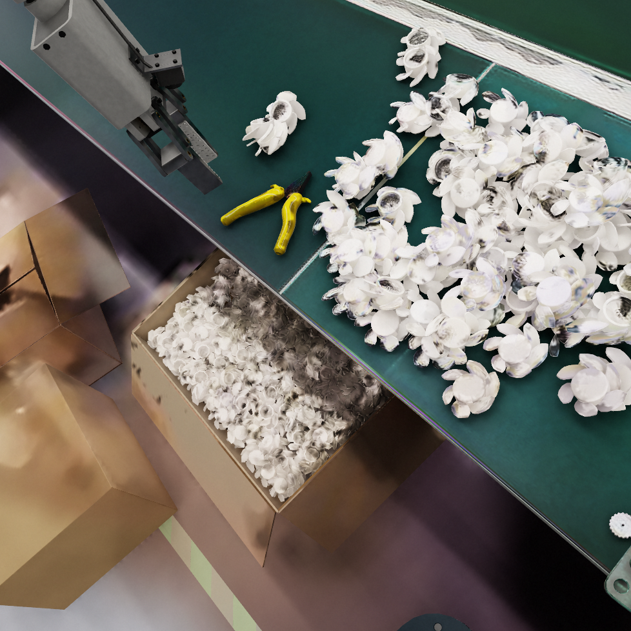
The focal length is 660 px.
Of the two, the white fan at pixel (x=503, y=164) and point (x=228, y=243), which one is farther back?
Point (x=228, y=243)

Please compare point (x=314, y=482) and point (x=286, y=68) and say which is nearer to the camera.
Point (x=286, y=68)

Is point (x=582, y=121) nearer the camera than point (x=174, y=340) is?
Yes

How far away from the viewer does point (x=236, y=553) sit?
Approximately 136.5 cm

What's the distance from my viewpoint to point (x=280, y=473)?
Approximately 108.9 cm

